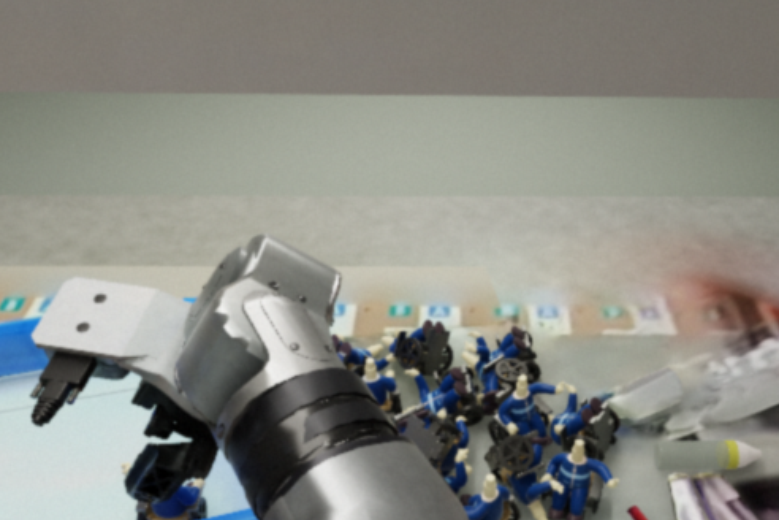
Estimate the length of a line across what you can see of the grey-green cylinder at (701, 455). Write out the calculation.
Real size ≈ 8.1 cm
Endpoints: (653, 455), (761, 455)
Apparent size = 761 - 653 = 108 px
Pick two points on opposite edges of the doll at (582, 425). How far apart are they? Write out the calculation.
Real size ≈ 4.8 cm
Endpoints: (559, 414), (615, 442)
Apparent size = √((615 - 559)² + (442 - 414)²) = 63 px
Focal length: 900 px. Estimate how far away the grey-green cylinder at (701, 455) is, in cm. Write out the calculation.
Depth = focal length × real size / apparent size = 900 × 8.1 / 108 = 67.5 cm
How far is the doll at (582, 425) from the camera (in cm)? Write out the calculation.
Depth = focal length × real size / apparent size = 900 × 4.8 / 63 = 68.6 cm
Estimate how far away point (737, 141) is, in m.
1.064
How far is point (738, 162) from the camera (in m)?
1.027
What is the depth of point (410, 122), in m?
1.078
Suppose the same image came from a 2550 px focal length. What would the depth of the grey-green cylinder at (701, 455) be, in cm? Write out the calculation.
Depth = focal length × real size / apparent size = 2550 × 8.1 / 108 = 191.2 cm
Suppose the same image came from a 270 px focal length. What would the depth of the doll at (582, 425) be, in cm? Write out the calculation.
Depth = focal length × real size / apparent size = 270 × 4.8 / 63 = 20.6 cm
